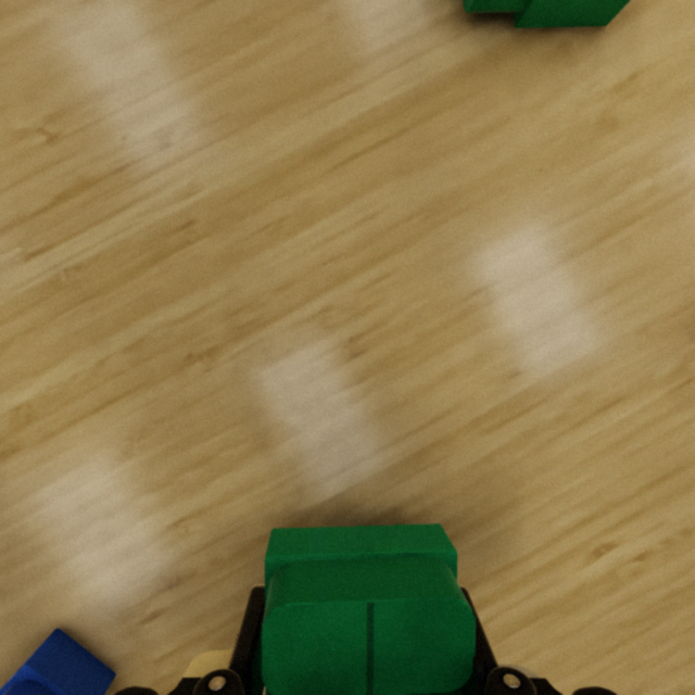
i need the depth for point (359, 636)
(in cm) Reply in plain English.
About 11.6cm from the camera.
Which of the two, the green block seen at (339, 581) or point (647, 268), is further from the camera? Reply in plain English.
I think point (647, 268).
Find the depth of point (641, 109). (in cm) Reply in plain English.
Looks like 17.3cm.
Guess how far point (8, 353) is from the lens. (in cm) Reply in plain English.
Its depth is about 16.4cm.
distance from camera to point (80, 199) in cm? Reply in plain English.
Roughly 16.2cm.
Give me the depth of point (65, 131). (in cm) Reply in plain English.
16.1cm.
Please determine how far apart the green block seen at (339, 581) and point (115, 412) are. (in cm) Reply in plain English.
Approximately 10.9cm.
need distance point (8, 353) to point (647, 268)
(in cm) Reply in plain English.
I'd say 26.1cm.
